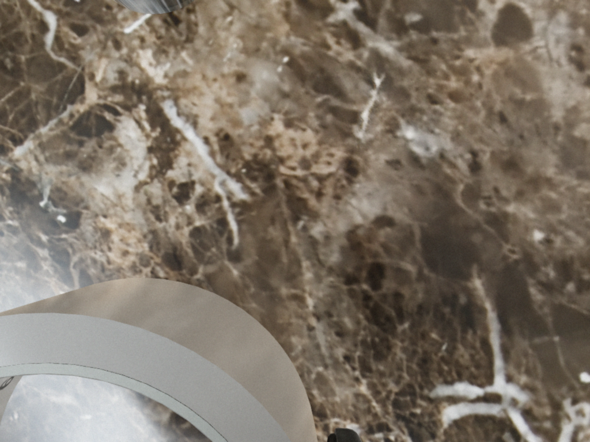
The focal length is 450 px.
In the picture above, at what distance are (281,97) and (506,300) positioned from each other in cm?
11.3

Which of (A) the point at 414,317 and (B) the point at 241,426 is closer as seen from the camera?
(B) the point at 241,426

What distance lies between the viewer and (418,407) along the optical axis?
0.544ft

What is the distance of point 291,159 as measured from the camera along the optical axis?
6.65 inches

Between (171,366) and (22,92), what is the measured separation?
0.149 metres

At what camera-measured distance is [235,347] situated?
0.087 m

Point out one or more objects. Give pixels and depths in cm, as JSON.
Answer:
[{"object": "tape roll", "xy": [233, 365], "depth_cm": 7.7}]

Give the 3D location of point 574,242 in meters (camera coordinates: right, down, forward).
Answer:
(0.104, 0.008, 0.167)

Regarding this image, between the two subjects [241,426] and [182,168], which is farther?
[182,168]

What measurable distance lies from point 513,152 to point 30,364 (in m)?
0.165

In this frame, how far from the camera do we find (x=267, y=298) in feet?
0.549

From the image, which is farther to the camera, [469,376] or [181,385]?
[469,376]

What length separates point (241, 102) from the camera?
0.170m

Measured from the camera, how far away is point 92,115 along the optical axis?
170 millimetres

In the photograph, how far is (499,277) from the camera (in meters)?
0.167

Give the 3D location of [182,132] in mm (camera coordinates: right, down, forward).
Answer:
(-42, -33, 170)

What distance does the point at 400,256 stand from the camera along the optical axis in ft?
0.549

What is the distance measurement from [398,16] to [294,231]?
3.56 inches
